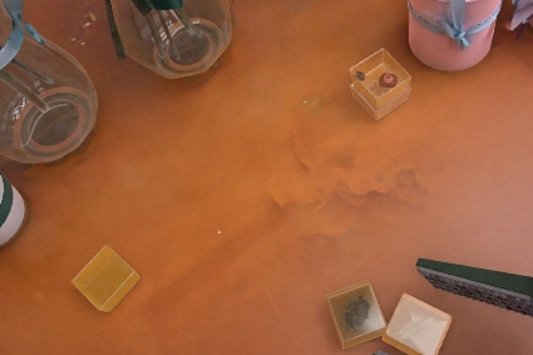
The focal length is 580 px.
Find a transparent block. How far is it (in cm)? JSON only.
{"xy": [419, 331], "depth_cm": 32.7}
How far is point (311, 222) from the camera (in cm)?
38.4
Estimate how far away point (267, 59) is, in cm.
45.3
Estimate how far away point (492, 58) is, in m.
0.424
